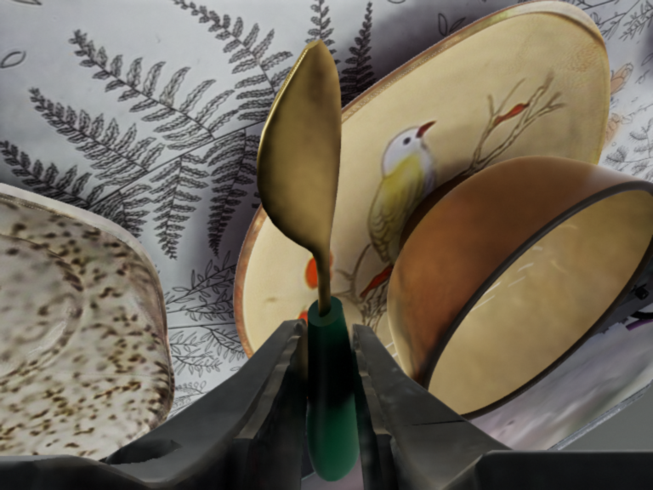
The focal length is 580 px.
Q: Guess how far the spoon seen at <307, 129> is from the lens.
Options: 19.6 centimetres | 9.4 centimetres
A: 9.4 centimetres
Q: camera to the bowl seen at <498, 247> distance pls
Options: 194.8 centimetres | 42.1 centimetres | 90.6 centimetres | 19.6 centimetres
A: 19.6 centimetres
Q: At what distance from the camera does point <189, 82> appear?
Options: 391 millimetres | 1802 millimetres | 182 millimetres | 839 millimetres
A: 182 millimetres
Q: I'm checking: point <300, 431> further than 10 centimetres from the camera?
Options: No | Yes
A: Yes
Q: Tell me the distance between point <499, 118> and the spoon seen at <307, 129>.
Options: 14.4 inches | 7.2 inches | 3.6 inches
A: 7.2 inches
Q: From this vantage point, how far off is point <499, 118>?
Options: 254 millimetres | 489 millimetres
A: 254 millimetres
